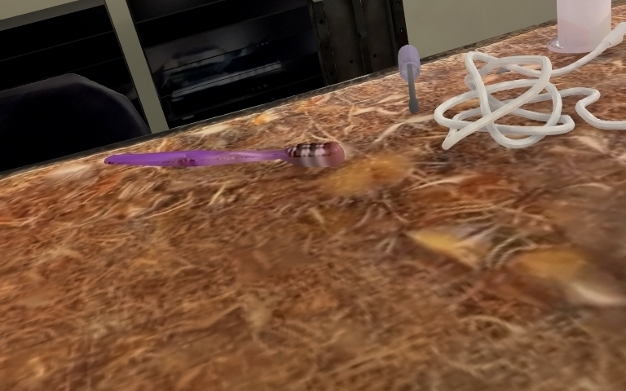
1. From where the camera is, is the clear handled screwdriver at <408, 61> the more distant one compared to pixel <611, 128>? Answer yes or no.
Yes
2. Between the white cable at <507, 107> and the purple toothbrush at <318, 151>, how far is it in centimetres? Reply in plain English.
Taking depth into account, the purple toothbrush at <318, 151> and the white cable at <507, 107> are 10.4 cm apart.
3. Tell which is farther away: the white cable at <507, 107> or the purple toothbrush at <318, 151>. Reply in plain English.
Of the pair the white cable at <507, 107> and the purple toothbrush at <318, 151>, the one farther out is the purple toothbrush.
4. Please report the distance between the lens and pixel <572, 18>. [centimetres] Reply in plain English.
From the look of it, pixel <572, 18> is 43.1 cm from the camera.
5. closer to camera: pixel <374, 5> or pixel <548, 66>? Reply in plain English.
From the camera's viewpoint, the closer of pixel <374, 5> and pixel <548, 66> is pixel <548, 66>.
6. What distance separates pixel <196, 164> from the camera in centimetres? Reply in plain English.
The distance from the camera to pixel <196, 164> is 38.1 cm.
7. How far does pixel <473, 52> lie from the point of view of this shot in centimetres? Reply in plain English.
Pixel <473, 52> appears at a camera distance of 34.6 cm.
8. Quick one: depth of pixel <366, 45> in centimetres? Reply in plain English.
Along the camera's viewing axis, pixel <366, 45> is 93.3 cm out.
